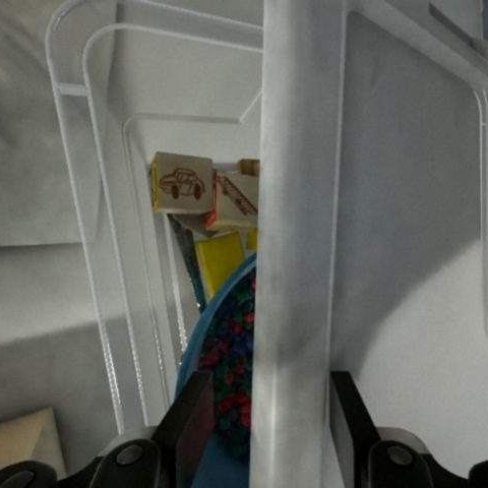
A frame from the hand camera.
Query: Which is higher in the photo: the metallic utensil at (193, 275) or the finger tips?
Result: the metallic utensil at (193, 275)
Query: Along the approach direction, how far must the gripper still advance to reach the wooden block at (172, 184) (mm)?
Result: 47 millimeters
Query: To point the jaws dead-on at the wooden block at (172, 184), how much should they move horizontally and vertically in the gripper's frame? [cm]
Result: 5.5 centimeters to the left, 8.6 centimeters up
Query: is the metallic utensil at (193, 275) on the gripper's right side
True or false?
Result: false
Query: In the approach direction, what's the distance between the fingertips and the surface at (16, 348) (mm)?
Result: 50 millimeters
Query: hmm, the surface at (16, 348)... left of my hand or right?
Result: left
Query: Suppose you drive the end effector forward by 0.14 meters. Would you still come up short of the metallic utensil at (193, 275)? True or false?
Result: false
